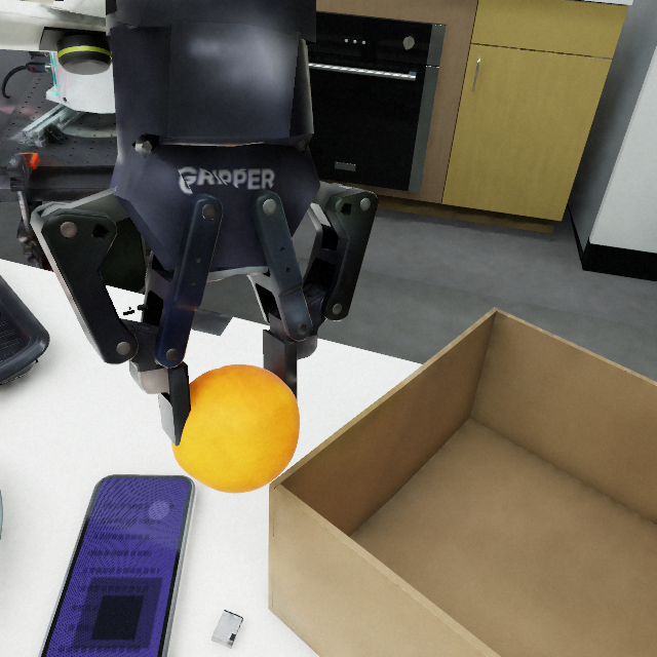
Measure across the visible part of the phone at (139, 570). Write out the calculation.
Real span ~ 7.3 cm
Edges: (70, 559), (182, 578)
Span in pixels = sqrt((182 - 70)**2 + (578 - 559)**2) = 114 px
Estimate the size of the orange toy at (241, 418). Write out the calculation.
Real span ~ 5.5 cm
Edges: (219, 491), (257, 366)
Span in pixels = sqrt((257 - 219)**2 + (491 - 366)**2) = 131 px
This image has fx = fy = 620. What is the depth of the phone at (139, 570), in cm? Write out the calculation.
Distance from the camera = focal length * real span / span in pixels = 620 * 7.3 / 114 = 39.7 cm
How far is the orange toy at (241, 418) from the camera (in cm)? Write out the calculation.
Distance from the camera = focal length * real span / span in pixels = 620 * 5.5 / 131 = 26.0 cm
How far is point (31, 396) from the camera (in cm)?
52.6
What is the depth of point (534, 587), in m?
0.406
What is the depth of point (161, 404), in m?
0.268
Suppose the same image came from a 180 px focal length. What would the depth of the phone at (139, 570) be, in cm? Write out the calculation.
Distance from the camera = focal length * real span / span in pixels = 180 * 7.3 / 114 = 11.5 cm
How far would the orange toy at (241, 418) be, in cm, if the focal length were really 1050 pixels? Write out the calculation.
Distance from the camera = focal length * real span / span in pixels = 1050 * 5.5 / 131 = 44.1 cm
